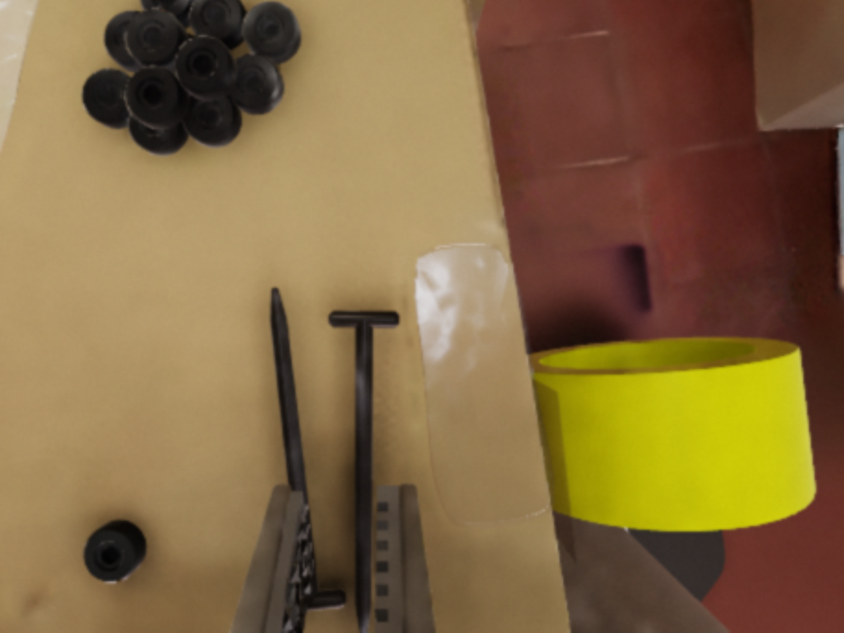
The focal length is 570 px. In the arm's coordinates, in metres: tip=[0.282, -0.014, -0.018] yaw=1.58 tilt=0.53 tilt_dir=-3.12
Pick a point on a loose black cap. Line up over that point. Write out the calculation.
Loose black cap: at (113, 547)
Spot straight below the gripper: (359, 468)
Error right in the picture ≈ -0.068 m
Error up in the picture ≈ -0.023 m
Picture right, in the arm's axes = (cos(yaw), sin(yaw)) = (cos(1.58), sin(1.58)) = (-0.009, 1.000)
Picture up, in the arm's axes = (-sin(yaw), cos(yaw)) = (-1.000, -0.009)
Move = error right · picture right + error up · picture up = -0.068 · (-0.009, 1.000) + (-0.023) · (-1.000, -0.009) = (0.024, -0.068) m
Goal = tip + move = (0.282, -0.014) + (0.024, -0.068) = (0.306, -0.082) m
Length of the move = √(0.024² + (-0.068)²) = 0.072 m
Already lined up (within 0.02 m)? 0.072 ≥ 0.02, so no
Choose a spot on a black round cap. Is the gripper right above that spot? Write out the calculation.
Black round cap: at (268, 82)
Spot straight below the gripper: (359, 468)
Error right in the picture ≈ -0.024 m
Error up in the picture ≈ 0.104 m
Picture right, in the arm's axes = (cos(yaw), sin(yaw)) = (cos(1.58), sin(1.58)) = (-0.009, 1.000)
Picture up, in the arm's axes = (-sin(yaw), cos(yaw)) = (-1.000, -0.009)
Move = error right · picture right + error up · picture up = -0.024 · (-0.009, 1.000) + 0.104 · (-1.000, -0.009) = (-0.104, -0.025) m
Goal = tip + move = (0.282, -0.014) + (-0.104, -0.025) = (0.178, -0.039) m
Length of the move = √((-0.104)² + (-0.025)²) = 0.107 m
Lined up (within 0.02 m)? 0.107 ≥ 0.02, so no
